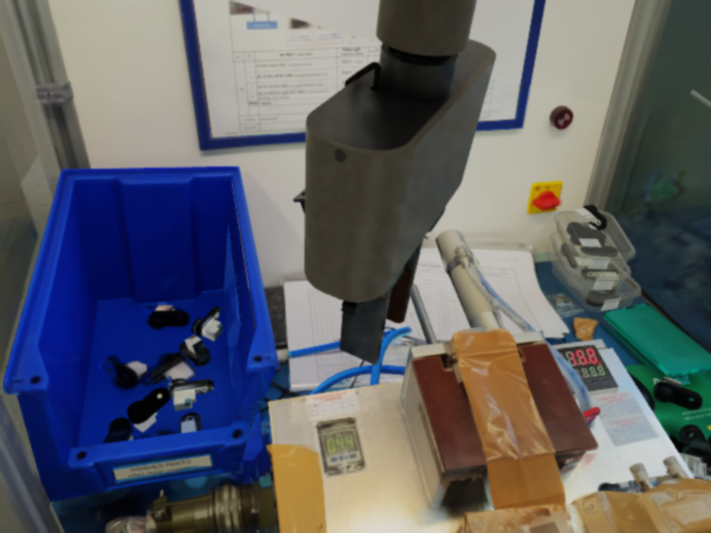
> Order the green rectangular slab at (647, 319) and point (206, 422) by distance to the camera: which is closest?
Point (206, 422)
> Order point (343, 489) and point (189, 383) by distance to the camera: which is closest?
Point (343, 489)
> Order point (318, 280) and point (151, 466) by distance to the camera: which is closest?
Point (318, 280)
